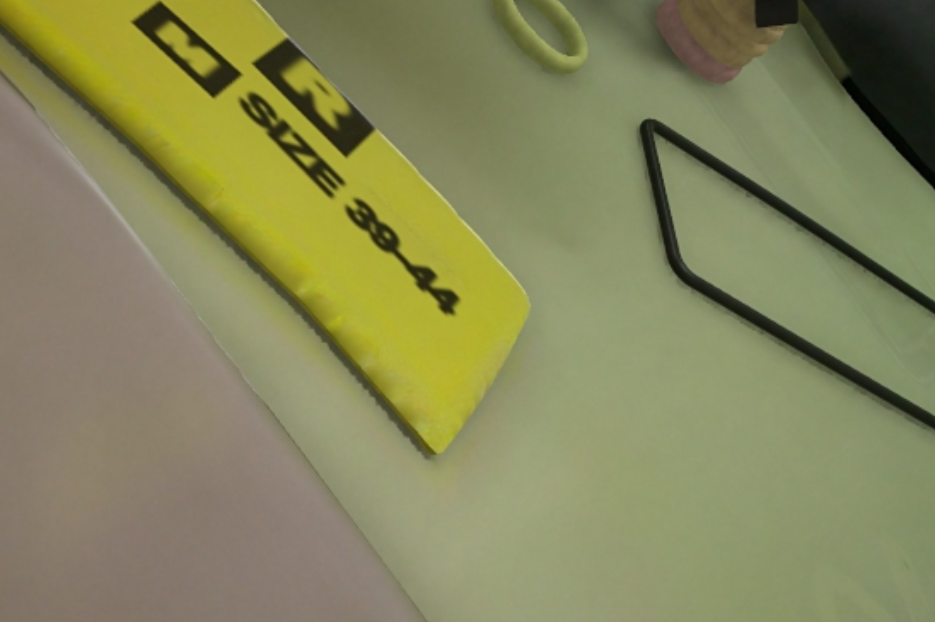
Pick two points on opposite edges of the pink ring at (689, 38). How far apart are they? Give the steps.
Actual size ≈ 4.1 cm
Edges: (660, 4), (726, 83)
Size in pixels = √((726 − 660)² + (83 − 4)²) = 103 px
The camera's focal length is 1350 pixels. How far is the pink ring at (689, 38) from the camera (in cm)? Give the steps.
Distance from the camera = focal length × actual size ÷ size in pixels = 1350 × 4.1 ÷ 103 = 53.7 cm
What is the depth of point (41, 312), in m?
0.218
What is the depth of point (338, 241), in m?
0.317
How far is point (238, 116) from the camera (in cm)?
32.1
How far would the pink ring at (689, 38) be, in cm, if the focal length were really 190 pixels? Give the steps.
Distance from the camera = focal length × actual size ÷ size in pixels = 190 × 4.1 ÷ 103 = 7.6 cm
